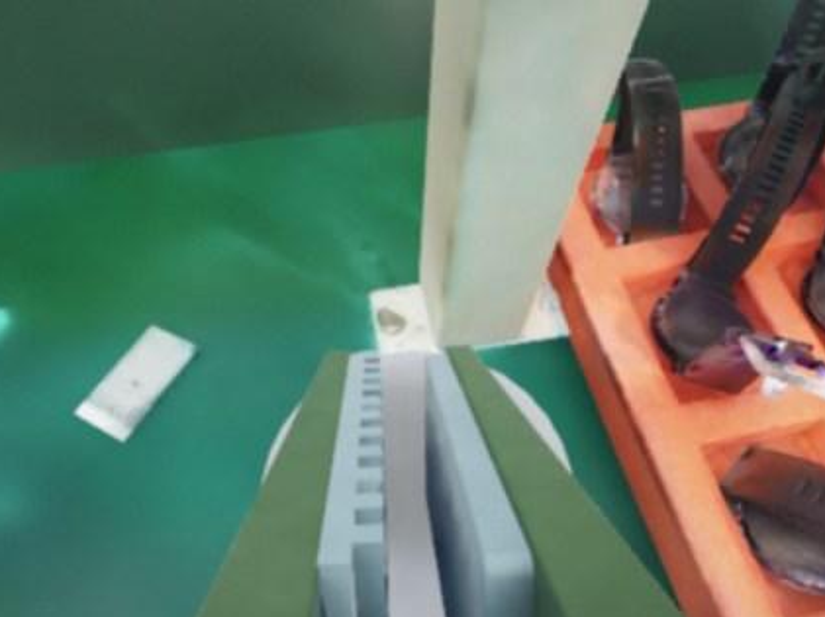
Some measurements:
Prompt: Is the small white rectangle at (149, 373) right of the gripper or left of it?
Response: left

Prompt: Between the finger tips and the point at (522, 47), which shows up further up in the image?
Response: the point at (522, 47)

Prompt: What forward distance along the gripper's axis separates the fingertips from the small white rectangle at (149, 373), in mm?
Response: 165 millimetres

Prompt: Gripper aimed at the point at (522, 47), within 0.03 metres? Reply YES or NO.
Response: NO

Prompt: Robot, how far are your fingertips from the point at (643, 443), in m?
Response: 0.16 metres

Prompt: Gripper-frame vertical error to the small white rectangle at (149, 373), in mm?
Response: 45 millimetres down

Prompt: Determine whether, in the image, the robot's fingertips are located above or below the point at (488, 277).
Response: below

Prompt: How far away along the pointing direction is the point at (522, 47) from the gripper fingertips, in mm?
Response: 71 millimetres

